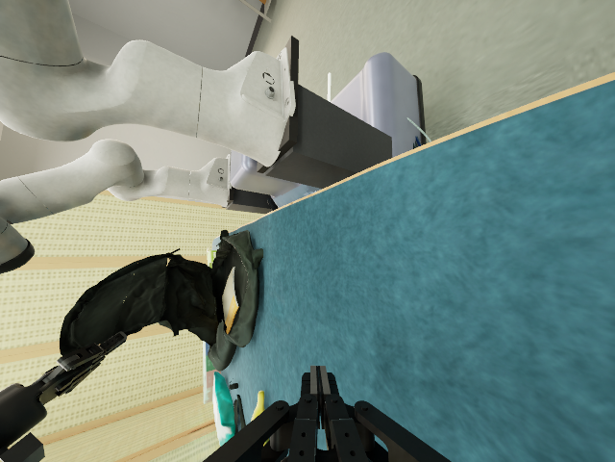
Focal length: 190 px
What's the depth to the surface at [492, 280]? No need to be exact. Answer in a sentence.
The distance from the camera to the surface at [492, 280] is 11 cm.
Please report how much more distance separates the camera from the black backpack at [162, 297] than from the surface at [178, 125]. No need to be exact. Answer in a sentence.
Depth-wise, the black backpack at [162, 297] exceeds the surface at [178, 125] by 21 cm.
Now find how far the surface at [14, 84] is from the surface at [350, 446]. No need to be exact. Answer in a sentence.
The direct distance between the surface at [350, 446] and the surface at [14, 84] works out to 47 cm.
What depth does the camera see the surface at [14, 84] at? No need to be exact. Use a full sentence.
The camera's distance to the surface at [14, 84] comes out to 22 cm.
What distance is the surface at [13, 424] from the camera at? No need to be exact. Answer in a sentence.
Measured from the camera, the surface at [13, 424] is 27 cm away.
